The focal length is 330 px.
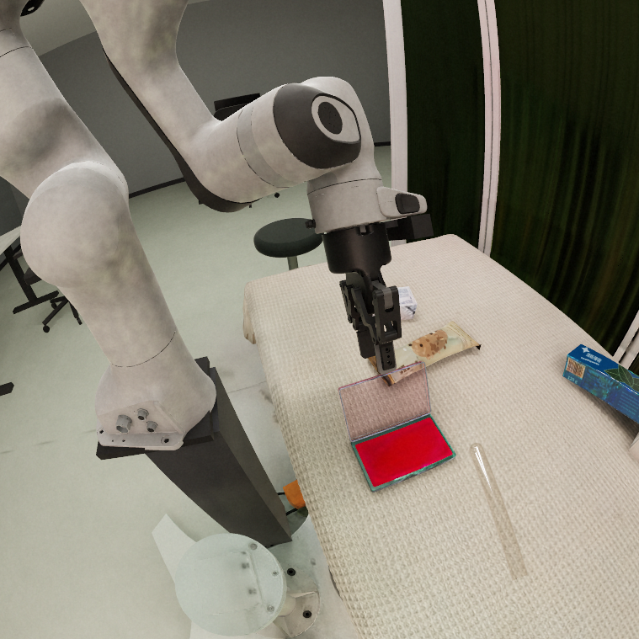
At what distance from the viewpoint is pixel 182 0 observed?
0.17m

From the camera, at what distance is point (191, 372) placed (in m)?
0.45

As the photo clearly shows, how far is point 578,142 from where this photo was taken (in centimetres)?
46.8

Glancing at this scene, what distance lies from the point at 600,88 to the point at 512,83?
18.6 centimetres

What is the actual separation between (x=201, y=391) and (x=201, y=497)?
0.29 meters

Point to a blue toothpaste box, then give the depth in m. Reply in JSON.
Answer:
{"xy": [623, 382], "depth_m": 0.354}

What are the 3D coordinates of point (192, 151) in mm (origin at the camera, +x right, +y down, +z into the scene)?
(-128, -169, 291)

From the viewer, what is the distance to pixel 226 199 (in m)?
0.32

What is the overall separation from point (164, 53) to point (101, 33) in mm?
70

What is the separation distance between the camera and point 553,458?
1.185 ft

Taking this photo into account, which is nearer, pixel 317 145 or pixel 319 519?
pixel 317 145

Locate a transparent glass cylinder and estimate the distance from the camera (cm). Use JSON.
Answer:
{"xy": [487, 481], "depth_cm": 34.4}

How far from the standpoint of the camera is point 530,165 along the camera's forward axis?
0.59m

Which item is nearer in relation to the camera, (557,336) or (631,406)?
(631,406)

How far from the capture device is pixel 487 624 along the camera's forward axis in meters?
0.22

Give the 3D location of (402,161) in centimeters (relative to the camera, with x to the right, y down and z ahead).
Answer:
(35.3, -67.5, 128.7)

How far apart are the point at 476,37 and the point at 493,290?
21.43 inches

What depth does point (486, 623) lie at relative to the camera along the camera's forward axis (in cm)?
22.1

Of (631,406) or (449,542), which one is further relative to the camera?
(631,406)
